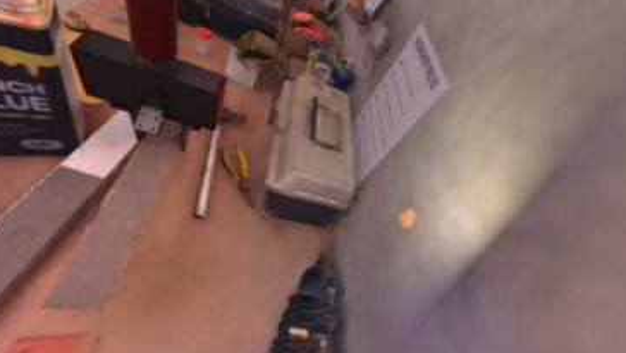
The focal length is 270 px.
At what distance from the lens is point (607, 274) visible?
0.161 m

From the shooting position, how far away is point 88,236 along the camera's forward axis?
39.2cm

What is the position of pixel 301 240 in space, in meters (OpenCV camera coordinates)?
(-0.017, 0.141, 0.610)

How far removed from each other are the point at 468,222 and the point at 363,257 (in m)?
0.233

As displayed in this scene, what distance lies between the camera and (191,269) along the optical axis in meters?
0.502

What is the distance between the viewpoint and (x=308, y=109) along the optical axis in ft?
2.119

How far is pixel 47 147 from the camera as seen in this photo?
52.3cm

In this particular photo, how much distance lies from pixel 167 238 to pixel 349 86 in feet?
2.026

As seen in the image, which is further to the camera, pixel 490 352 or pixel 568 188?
pixel 490 352

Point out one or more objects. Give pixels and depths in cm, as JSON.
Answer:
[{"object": "grey strip", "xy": [140, 191], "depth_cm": 44.2}, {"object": "yellow pliers", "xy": [241, 185], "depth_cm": 63.1}]

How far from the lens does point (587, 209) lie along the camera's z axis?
182mm

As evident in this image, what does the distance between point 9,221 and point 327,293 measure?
0.470 meters

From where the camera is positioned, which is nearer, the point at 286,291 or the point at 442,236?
the point at 442,236

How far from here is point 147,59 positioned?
14.10 inches

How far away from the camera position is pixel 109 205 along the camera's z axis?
0.419m

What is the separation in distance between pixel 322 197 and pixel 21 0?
0.480m

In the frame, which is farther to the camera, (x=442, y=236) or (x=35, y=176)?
(x=35, y=176)

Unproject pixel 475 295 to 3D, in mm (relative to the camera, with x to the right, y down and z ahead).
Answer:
(165, 119, 253)
